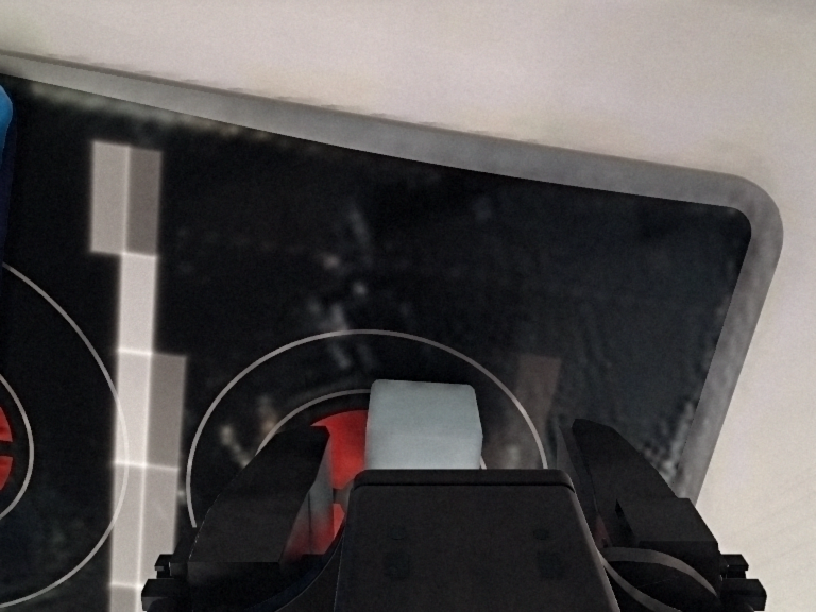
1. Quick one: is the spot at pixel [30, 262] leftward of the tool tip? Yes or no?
Yes
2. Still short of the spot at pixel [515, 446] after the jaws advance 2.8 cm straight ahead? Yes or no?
No
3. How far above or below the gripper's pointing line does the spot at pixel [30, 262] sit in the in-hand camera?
Up: 4.1 cm
